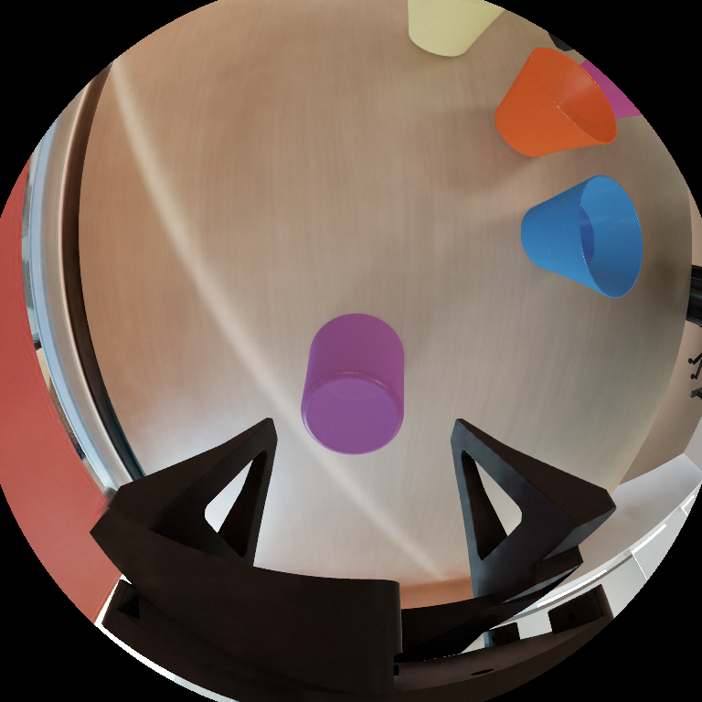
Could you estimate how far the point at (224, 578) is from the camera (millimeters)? 29 mm
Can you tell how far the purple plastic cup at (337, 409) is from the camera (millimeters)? 132 mm
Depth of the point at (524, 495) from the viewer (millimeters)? 51 mm
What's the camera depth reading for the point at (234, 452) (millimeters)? 75 mm
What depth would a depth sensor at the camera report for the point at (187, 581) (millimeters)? 27 mm
